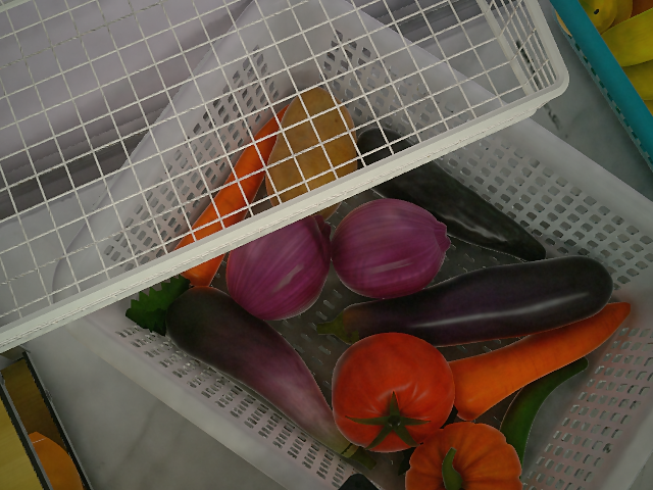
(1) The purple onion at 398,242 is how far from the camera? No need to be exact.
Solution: 77cm.
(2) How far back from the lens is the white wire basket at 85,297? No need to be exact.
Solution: 44cm.
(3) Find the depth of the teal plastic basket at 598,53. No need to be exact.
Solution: 76cm.
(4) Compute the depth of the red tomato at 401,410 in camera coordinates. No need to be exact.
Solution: 76cm.
